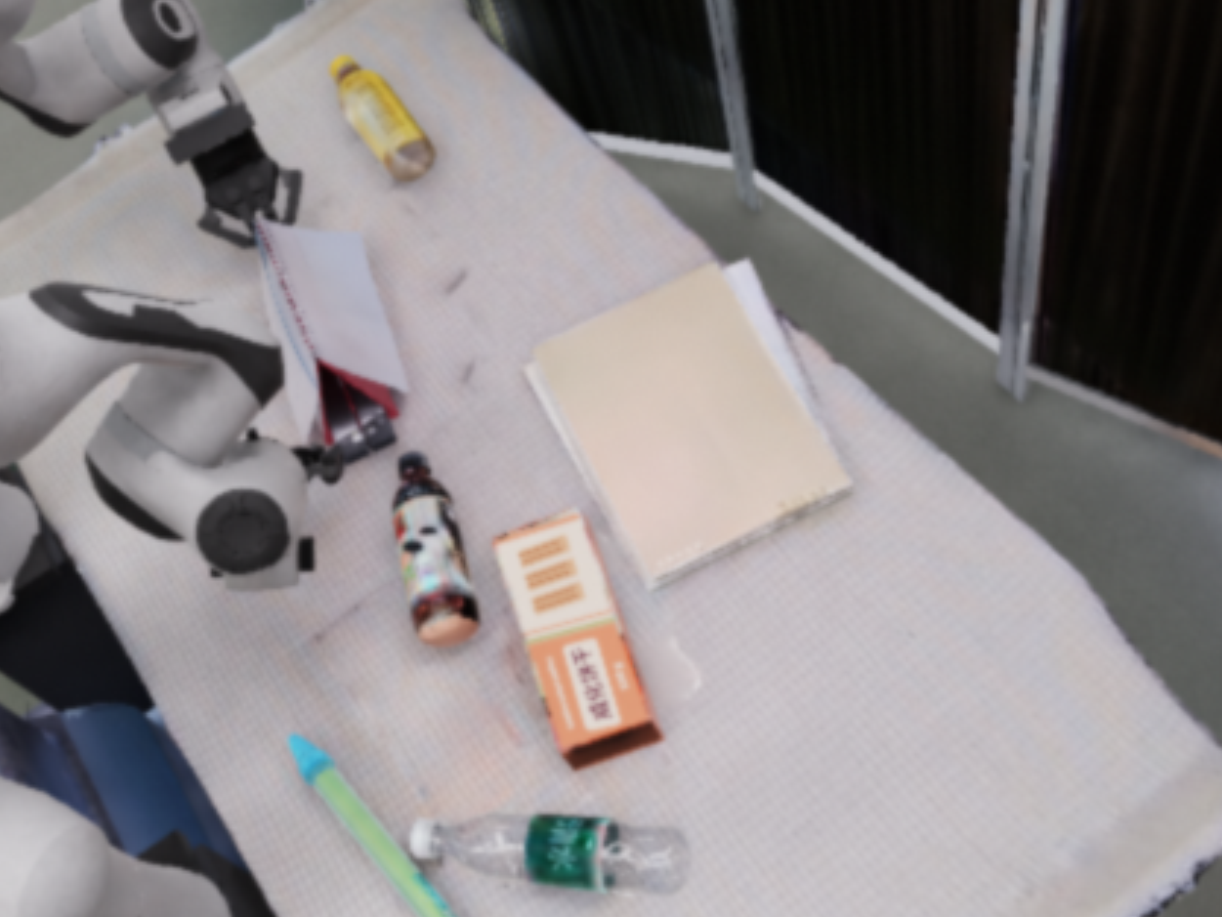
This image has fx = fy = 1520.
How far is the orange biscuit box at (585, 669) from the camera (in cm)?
141.7
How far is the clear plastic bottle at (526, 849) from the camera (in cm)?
127.0
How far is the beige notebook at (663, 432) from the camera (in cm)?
144.9
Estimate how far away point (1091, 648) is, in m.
1.266
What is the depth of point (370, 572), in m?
1.469
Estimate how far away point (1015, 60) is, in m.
1.678
